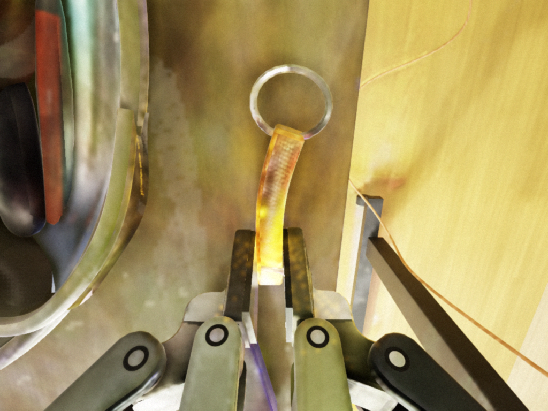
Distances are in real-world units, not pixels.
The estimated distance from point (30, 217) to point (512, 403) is 22.8 inches.
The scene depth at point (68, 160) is 3.7 inches.
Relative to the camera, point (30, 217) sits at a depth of 3.8 inches.
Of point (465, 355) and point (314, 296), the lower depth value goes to point (314, 296).
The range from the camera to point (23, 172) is 3.7 inches.
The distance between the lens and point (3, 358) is 3.8 inches.
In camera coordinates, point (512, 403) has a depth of 15.5 inches.
